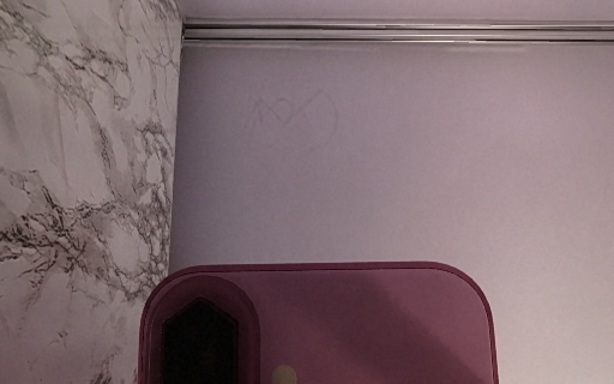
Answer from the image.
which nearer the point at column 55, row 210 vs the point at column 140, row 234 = the point at column 55, row 210
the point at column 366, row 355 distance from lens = 3.4 inches
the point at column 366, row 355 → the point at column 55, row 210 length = 12.6 inches
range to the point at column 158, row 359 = 3.4 inches
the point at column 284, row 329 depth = 3.5 inches
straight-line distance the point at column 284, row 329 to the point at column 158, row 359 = 1.0 inches
